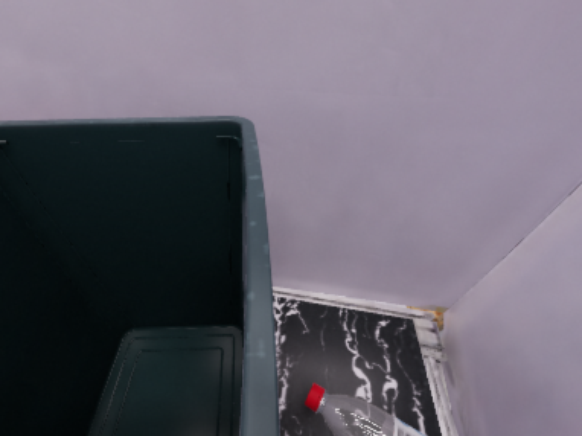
If you measured from the camera, would point (x=477, y=330) or point (x=15, y=387) be closer?
=> Point (x=15, y=387)
I want to know how far point (x=99, y=386) is from the camera. Report lengths in mm.
=> 323 mm
Determine whether point (x=52, y=304) is located at a distance greater than 400 mm from the camera.
=> No
How far is it from point (x=93, y=400) over to point (x=52, y=304)? Report lengths in mm.
=> 167 mm
Estimate how far from the lens point (x=58, y=38) is. Report lengths in mm.
=> 284 mm
